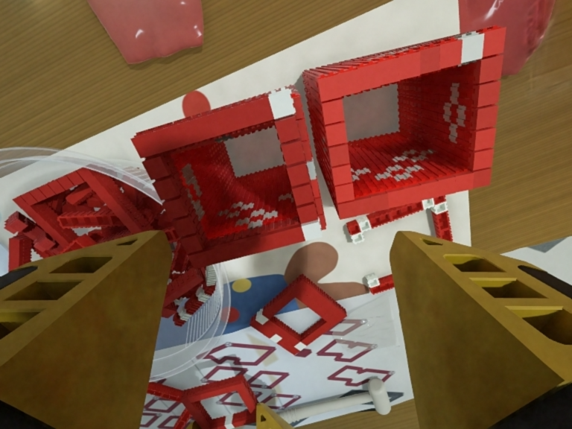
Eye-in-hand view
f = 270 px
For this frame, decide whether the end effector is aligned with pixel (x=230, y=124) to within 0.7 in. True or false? false
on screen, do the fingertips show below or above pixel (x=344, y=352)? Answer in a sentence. The fingertips appear above pixel (x=344, y=352) in the picture.
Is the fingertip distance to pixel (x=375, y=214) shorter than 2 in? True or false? false
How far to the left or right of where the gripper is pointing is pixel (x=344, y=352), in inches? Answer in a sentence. Taken left-right from the claw, pixel (x=344, y=352) is located 2.4 in right.
